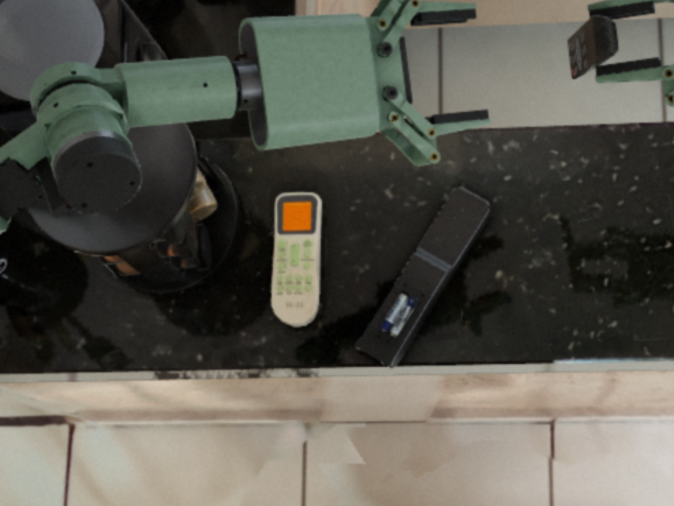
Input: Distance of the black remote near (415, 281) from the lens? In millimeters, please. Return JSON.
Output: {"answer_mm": 1345}
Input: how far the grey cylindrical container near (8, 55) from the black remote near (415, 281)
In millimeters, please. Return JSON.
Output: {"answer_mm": 470}
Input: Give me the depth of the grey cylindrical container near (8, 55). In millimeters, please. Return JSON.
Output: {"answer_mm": 1294}
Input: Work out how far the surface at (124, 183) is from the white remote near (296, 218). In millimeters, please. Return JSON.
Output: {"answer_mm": 508}
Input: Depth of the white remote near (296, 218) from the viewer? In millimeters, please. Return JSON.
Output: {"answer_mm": 1375}
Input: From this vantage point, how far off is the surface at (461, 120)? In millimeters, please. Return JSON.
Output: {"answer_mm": 1031}
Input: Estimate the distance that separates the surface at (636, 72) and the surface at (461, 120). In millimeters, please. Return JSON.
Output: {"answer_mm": 143}
